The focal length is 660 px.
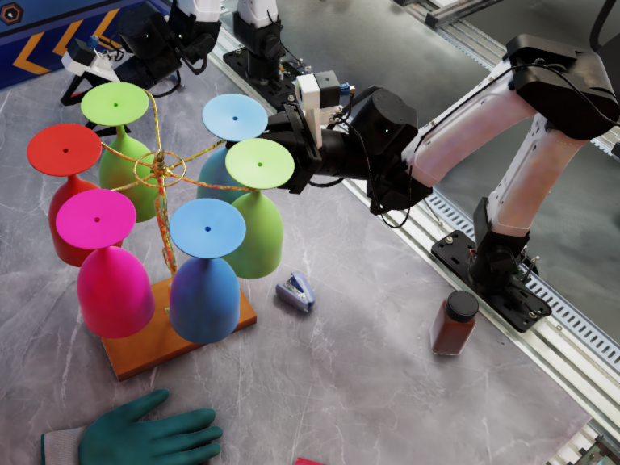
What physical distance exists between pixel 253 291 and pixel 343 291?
14.0 centimetres

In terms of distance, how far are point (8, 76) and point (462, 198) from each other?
0.930 meters

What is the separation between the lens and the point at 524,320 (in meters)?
1.001

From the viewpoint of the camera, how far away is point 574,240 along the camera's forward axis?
1145 millimetres

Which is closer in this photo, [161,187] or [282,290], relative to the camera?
[161,187]

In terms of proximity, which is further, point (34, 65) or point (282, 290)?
point (34, 65)

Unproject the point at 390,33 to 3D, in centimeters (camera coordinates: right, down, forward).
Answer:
(18.2, -45.2, 148.9)

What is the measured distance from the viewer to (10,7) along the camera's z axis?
1230mm

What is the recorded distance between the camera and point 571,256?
1121 millimetres

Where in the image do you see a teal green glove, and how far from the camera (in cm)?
[91, 438], 82.5 cm

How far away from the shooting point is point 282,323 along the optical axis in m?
0.982

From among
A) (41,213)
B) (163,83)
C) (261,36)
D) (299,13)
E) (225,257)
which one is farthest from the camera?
(299,13)

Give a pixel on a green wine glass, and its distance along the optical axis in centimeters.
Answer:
(103,110), 74.0 centimeters

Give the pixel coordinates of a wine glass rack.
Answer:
(155, 334)

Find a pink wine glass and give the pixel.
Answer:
(101, 297)

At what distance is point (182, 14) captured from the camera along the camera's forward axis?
1.091 meters

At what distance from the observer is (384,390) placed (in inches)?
36.53

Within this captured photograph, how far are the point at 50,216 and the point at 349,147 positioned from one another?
0.370 meters

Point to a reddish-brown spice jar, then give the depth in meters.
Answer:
(441, 337), 0.937 meters

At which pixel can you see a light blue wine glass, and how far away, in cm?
(221,111), 75.1 cm

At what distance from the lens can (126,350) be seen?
90.7 cm

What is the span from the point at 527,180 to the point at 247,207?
0.369m

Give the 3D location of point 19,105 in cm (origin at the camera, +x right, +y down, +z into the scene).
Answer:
(-54.7, -23.9, 123.5)
